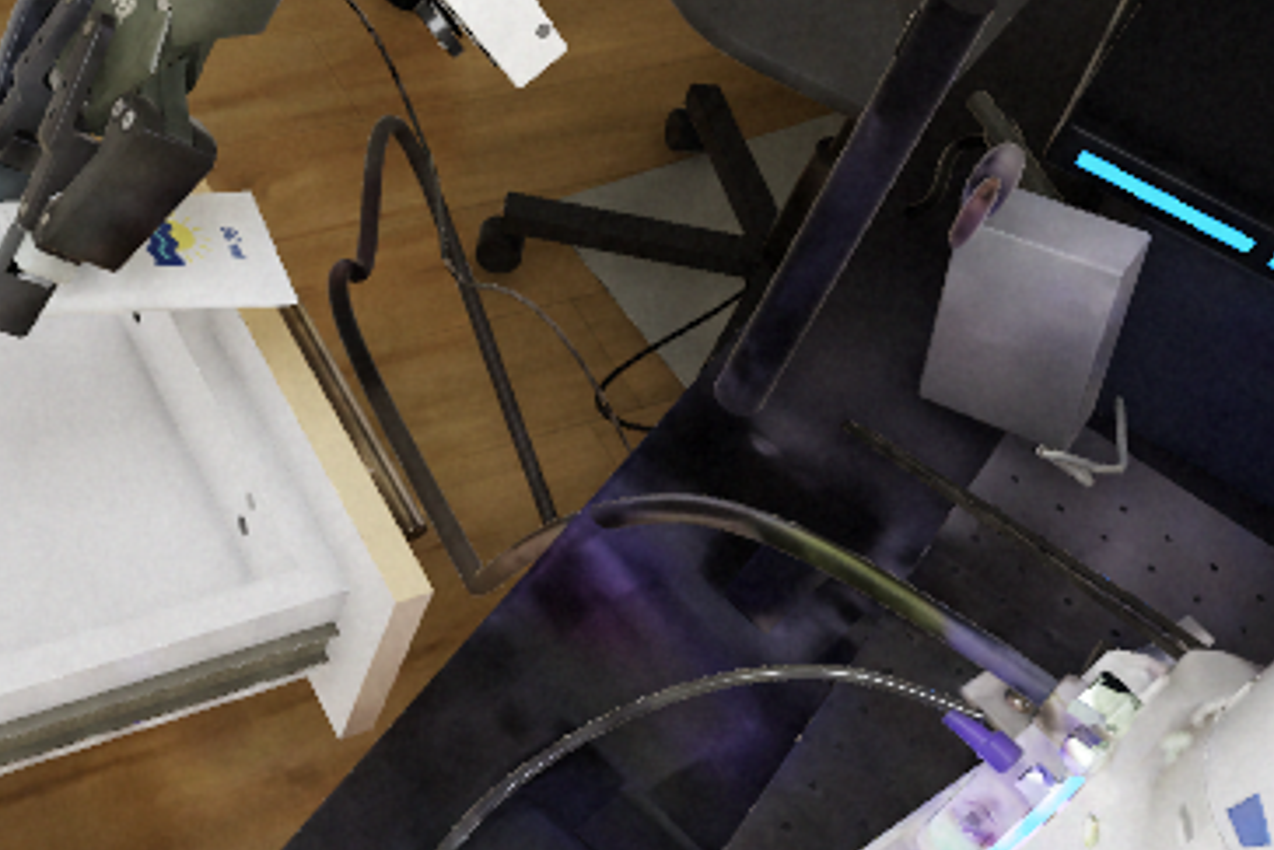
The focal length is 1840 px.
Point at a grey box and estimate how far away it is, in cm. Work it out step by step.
Pixel: (1034, 267)
Edges: (991, 426), (1064, 206)
Size in the image = sqrt((1064 - 991)**2 + (426 - 206)**2) = 232 px
Actual size ~ 11.8 cm
Depth = focal length * actual size / size in the image = 1840 * 11.8 / 232 = 93.6 cm
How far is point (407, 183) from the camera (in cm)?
200.9
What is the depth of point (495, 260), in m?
1.935
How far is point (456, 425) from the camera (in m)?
1.817
